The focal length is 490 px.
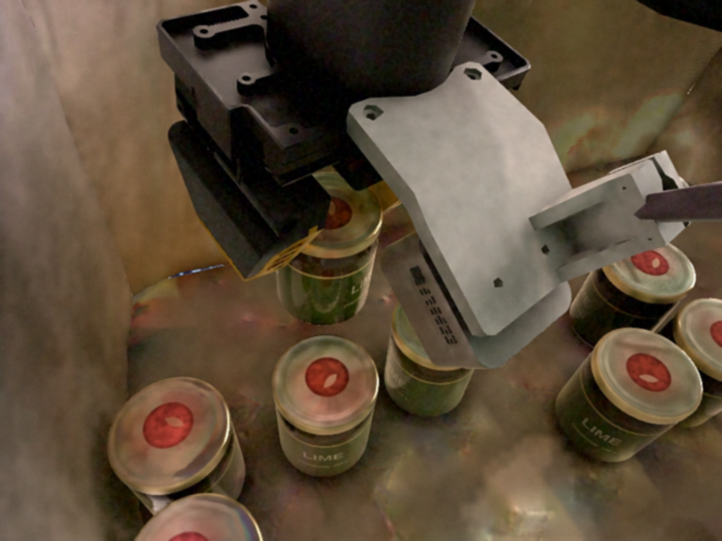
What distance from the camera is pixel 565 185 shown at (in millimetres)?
139

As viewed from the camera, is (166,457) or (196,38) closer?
(196,38)

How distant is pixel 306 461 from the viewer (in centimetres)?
23.7

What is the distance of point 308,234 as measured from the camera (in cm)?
15.9

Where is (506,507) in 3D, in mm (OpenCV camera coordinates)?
(75, 122, 249)

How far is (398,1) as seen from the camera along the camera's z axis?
111 millimetres

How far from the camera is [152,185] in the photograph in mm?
285

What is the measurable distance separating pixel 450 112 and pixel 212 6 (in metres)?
0.16

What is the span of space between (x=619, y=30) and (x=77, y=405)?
1.299 feet

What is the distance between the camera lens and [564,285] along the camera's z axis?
14.2 cm

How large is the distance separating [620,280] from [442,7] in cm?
20.5

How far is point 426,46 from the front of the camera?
0.12 metres

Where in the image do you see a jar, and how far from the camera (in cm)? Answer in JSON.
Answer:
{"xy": [171, 427], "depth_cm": 20.1}

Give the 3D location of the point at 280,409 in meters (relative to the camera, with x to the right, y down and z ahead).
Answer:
(-0.035, 0.060, 0.211)

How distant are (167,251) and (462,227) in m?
0.25

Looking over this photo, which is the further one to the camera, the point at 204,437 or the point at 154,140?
the point at 154,140

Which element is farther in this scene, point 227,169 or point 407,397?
point 407,397

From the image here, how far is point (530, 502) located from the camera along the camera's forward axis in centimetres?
25.1
